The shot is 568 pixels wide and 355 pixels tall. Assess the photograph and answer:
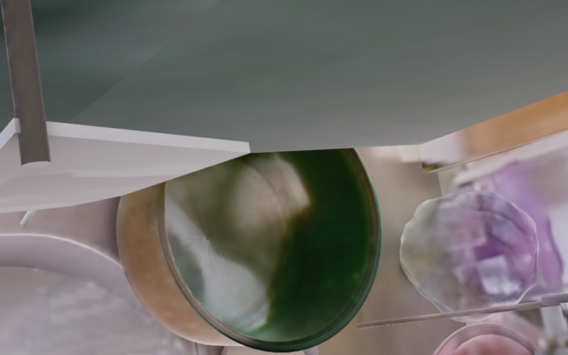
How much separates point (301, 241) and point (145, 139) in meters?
0.824

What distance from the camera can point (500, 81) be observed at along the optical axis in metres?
0.334

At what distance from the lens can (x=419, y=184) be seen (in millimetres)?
2152

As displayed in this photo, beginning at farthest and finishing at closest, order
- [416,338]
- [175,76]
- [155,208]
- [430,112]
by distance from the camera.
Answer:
[416,338]
[155,208]
[430,112]
[175,76]

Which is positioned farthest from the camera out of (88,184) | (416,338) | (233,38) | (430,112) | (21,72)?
(416,338)

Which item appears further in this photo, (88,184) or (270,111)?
(270,111)

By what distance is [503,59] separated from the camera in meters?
0.299

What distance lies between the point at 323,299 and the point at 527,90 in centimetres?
56.0

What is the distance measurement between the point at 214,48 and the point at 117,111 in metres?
0.061

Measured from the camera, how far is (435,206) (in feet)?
6.322

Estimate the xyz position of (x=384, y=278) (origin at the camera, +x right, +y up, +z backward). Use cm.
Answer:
(21.9, -22.1, -204.2)

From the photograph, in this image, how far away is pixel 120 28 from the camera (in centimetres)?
20.8

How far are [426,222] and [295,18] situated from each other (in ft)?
5.719

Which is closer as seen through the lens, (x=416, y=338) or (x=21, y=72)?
(x=21, y=72)

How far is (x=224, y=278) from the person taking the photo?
36.44 inches

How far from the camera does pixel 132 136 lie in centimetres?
14.4

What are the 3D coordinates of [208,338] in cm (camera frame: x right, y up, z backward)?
(-6.6, -14.2, -82.8)

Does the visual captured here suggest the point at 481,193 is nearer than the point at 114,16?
No

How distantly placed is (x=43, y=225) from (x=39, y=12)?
682mm

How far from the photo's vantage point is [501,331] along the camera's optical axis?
5.963ft

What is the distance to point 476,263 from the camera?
1.824 metres

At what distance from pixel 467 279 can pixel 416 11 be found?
1662 mm

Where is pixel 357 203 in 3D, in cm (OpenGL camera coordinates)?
(7.1, -2.5, -90.0)
